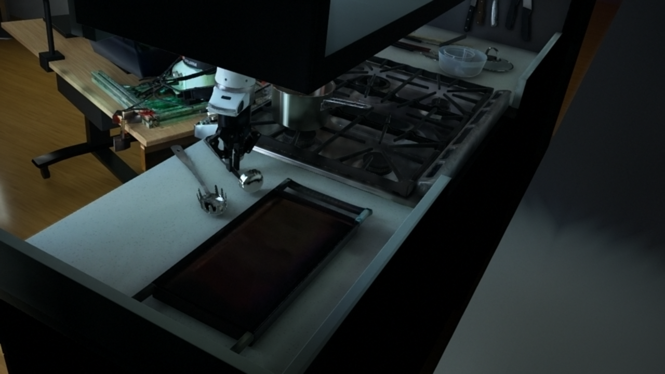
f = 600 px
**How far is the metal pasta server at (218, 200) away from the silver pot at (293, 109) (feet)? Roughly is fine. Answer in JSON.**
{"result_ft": 1}

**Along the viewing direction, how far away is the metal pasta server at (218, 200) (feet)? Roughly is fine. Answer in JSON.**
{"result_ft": 4}

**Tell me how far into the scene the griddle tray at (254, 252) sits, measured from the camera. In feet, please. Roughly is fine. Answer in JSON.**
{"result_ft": 4}

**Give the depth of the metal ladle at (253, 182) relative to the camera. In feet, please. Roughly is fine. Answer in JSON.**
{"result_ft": 4}

